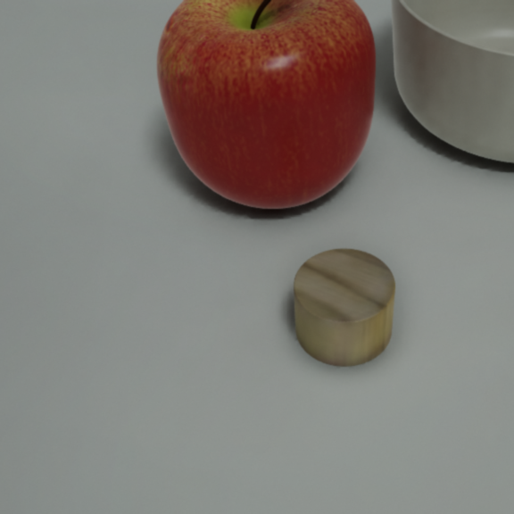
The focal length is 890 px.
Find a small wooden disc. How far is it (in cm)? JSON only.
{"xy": [362, 286], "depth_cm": 27.2}
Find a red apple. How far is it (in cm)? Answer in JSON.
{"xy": [256, 137], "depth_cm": 28.8}
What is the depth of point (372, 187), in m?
0.34
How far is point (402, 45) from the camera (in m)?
0.33
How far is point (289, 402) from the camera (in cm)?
26.8
